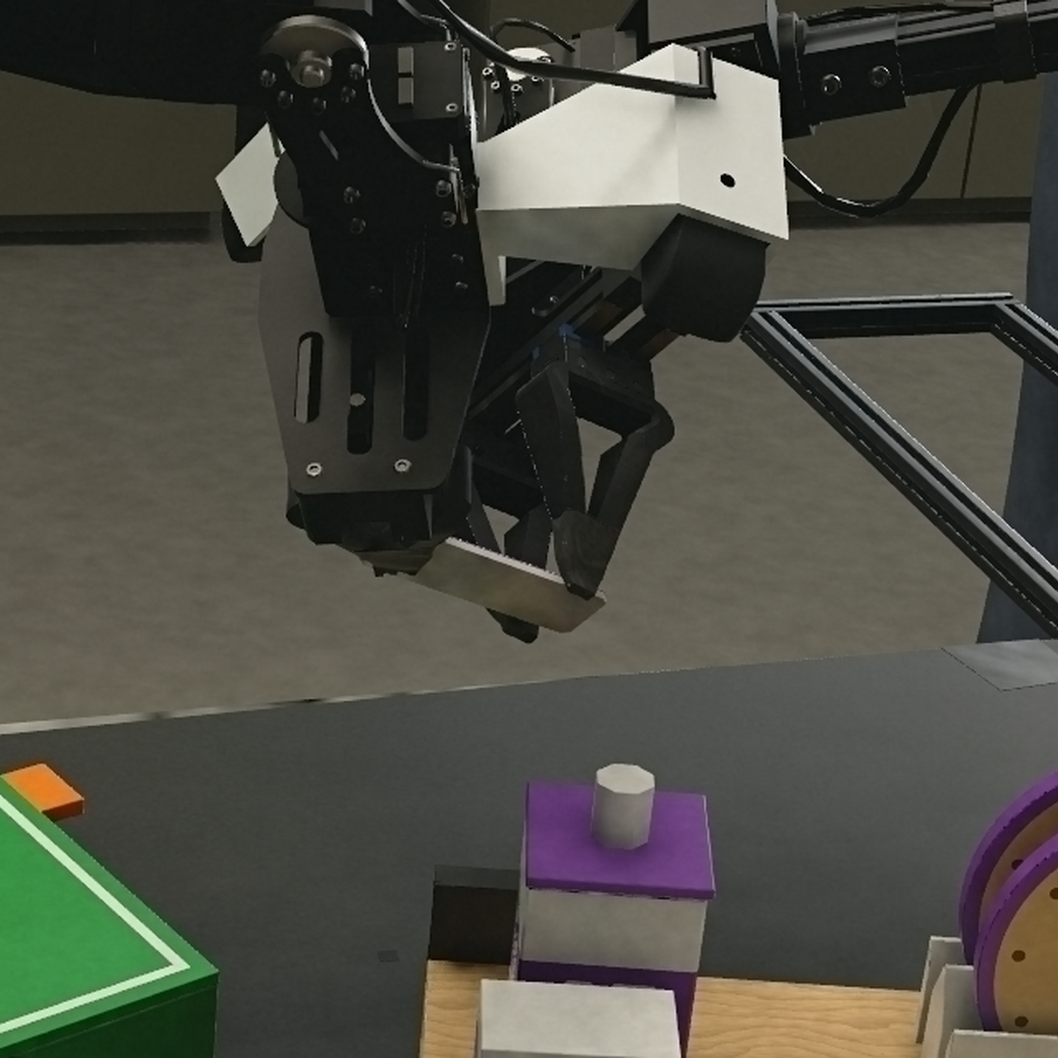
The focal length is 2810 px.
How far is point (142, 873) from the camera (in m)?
1.135
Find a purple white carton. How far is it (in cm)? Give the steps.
Location: (668, 852)
Edge pixels: (525, 822), (708, 835)
Size in pixels = √((708 - 525)² + (835 - 822)²) = 183 px
Physical size ≈ 5.2 cm
Distance from the camera = focal length · physical size / size in pixels = 2810 · 5.2 / 183 = 79.8 cm
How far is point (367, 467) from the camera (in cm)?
76.5
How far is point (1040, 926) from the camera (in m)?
0.798
